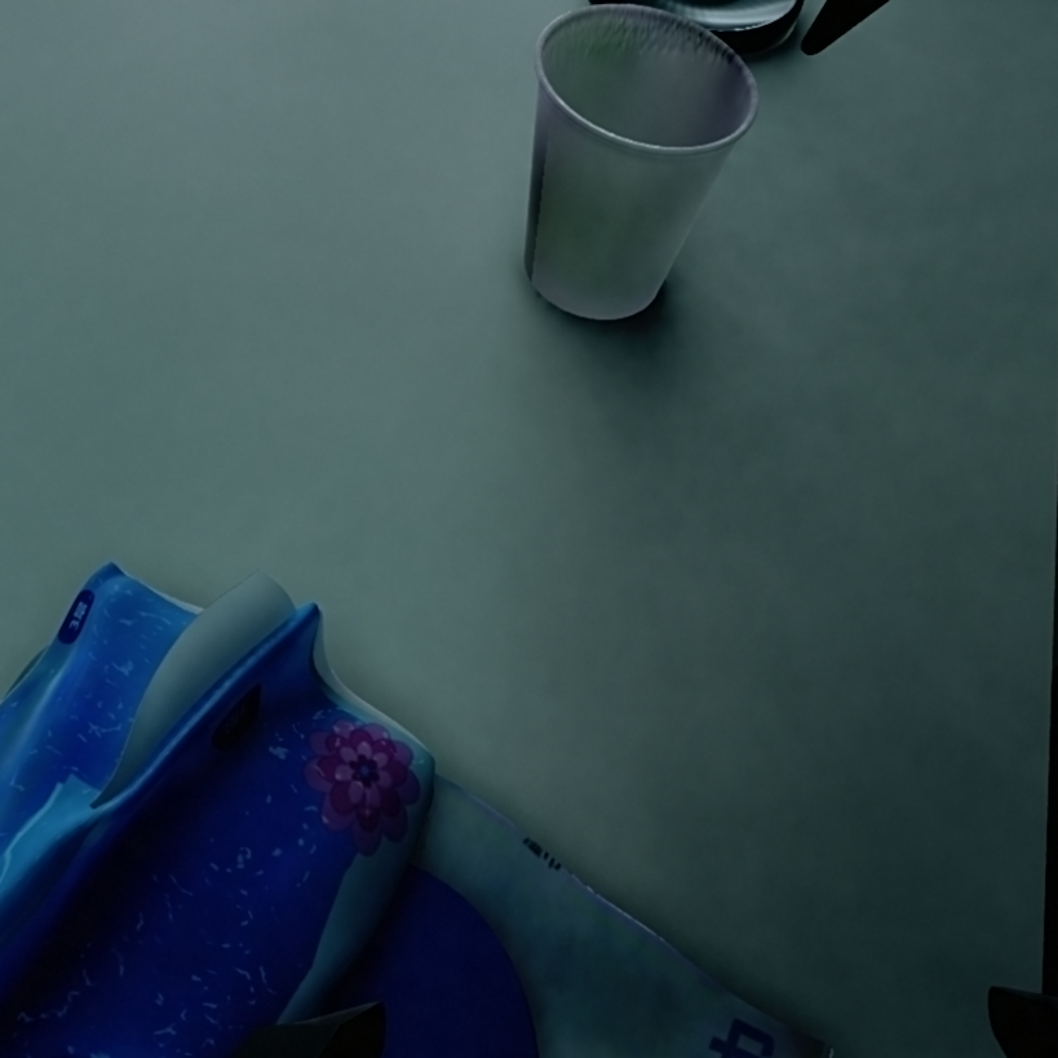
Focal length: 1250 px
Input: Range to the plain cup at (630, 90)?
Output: About 44.0 centimeters from the camera.
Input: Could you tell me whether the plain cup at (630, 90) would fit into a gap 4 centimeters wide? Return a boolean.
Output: false
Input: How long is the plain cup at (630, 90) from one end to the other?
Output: Estimated 10.3 centimeters.
